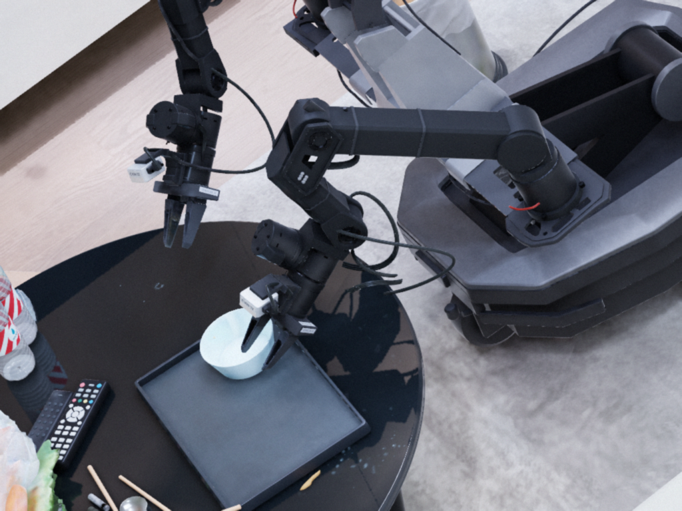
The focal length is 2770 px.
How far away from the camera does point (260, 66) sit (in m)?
5.36

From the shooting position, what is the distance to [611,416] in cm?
442.1

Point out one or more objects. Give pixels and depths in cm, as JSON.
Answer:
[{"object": "black remote control", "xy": [68, 433], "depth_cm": 417.7}, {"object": "black tray", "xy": [291, 430], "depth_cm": 403.8}]

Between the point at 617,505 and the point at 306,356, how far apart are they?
0.56m

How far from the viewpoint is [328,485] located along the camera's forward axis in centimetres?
394.7

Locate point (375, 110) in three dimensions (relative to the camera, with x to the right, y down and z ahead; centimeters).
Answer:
(4.9, -20.5, 390.8)

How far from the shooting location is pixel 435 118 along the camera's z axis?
154.15 inches

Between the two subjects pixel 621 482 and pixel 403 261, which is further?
pixel 403 261

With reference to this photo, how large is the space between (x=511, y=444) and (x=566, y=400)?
116mm

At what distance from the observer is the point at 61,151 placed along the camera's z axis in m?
5.39

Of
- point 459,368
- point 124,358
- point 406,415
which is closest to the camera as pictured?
point 406,415

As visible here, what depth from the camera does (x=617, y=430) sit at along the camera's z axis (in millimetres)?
4395

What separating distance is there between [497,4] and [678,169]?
0.95 metres

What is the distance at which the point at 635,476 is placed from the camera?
4.32m

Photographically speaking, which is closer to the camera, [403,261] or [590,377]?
[590,377]

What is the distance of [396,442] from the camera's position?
12.992ft

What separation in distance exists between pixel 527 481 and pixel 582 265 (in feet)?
1.18

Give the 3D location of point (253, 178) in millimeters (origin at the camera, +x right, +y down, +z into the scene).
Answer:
(-162, -143, 5127)
